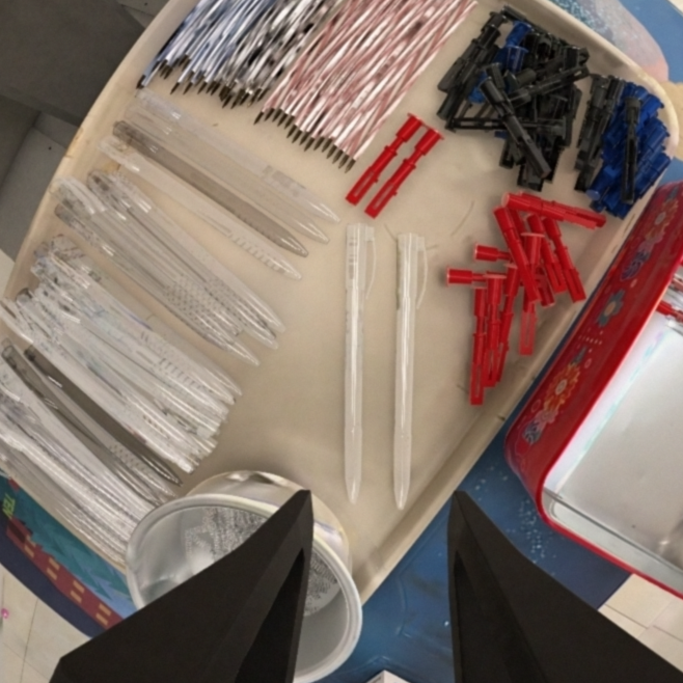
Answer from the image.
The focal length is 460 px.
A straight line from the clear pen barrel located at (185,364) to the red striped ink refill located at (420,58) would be 0.190 m long.
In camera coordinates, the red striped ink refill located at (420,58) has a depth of 0.200 m.
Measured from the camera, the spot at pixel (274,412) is 0.232 m away.
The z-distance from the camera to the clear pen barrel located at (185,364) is 0.216 m.
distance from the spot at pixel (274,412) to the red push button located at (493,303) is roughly 0.120 m
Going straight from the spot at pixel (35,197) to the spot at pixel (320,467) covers 0.510 m.
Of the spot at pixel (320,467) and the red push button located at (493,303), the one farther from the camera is the spot at pixel (320,467).
